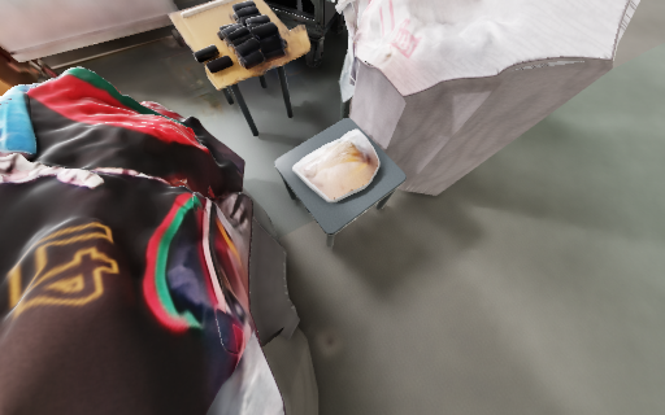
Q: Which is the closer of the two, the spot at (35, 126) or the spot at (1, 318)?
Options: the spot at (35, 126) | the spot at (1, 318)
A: the spot at (1, 318)
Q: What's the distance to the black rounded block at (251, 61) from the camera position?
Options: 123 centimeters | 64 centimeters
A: 64 centimeters
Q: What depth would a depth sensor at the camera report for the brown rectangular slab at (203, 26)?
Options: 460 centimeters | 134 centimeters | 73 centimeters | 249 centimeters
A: 73 centimeters
